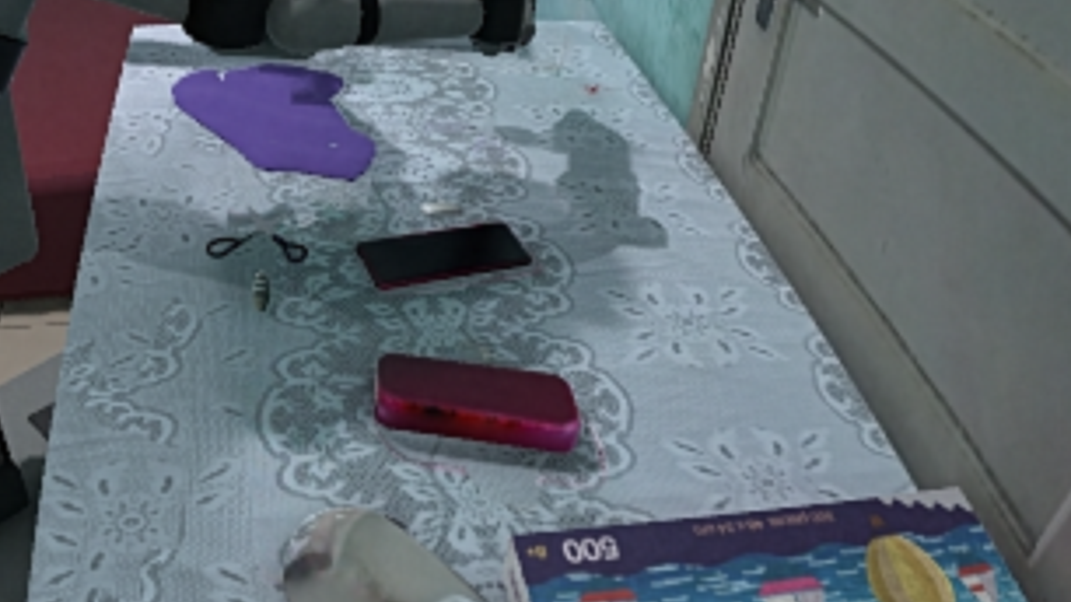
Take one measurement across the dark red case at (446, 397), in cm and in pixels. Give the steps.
True size ≈ 17.2 cm
Edge pixels: (374, 387), (580, 416)
Apparent size = √((580 − 374)² + (416 − 387)²) = 208 px
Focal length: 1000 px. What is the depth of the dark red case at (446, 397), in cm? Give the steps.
Depth = focal length × true size ÷ apparent size = 1000 × 17.2 ÷ 208 = 82.7 cm
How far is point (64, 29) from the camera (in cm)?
245.0
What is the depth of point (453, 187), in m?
1.131
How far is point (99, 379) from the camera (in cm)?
86.9
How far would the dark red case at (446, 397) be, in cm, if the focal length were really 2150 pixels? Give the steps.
Depth = focal length × true size ÷ apparent size = 2150 × 17.2 ÷ 208 = 177.8 cm
